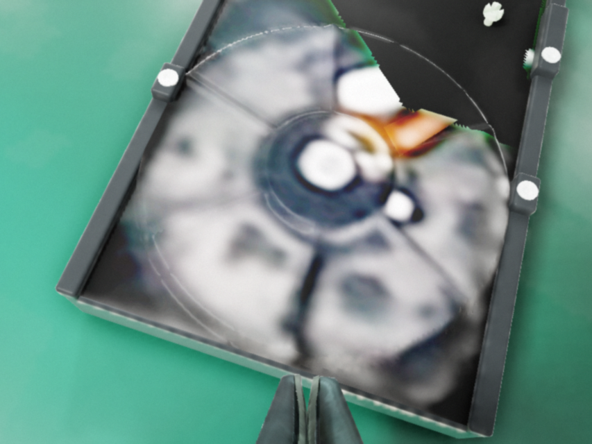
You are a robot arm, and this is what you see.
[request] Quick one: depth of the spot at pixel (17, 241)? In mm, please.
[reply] 154 millimetres
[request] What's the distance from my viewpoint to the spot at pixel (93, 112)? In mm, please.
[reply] 171 millimetres
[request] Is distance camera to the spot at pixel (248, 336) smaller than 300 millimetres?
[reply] Yes
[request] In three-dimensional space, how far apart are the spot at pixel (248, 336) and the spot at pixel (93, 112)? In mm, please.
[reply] 90 millimetres
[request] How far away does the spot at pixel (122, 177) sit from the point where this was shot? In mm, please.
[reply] 138 millimetres
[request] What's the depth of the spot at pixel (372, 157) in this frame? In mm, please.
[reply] 141 millimetres
